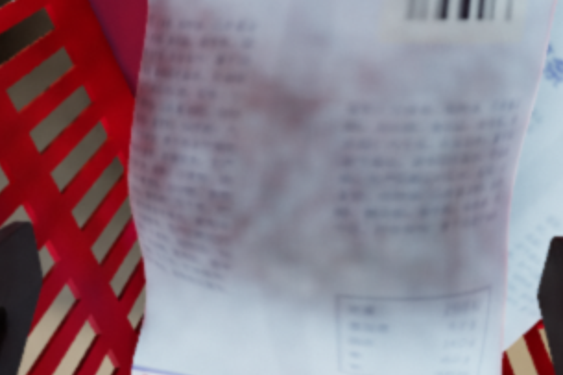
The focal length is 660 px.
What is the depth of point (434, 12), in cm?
13.5
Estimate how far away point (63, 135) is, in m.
0.192
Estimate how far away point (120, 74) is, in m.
0.229
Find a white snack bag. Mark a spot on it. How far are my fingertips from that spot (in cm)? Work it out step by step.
Where the fingertips would meet: at (288, 256), depth ~ 11.7 cm
White snack bag: at (366, 95), depth ~ 13.5 cm
Ahead = object depth - fingertip depth = 13.5 - 11.7 = 1.8 cm
Right of the fingertips ~ 1.7 cm
Down from the fingertips ~ -2.9 cm
Straight-line distance = sqrt(ahead**2 + right**2 + down**2) = sqrt(1.8**2 + 1.7**2 + (-2.9)**2) = 3.8 cm
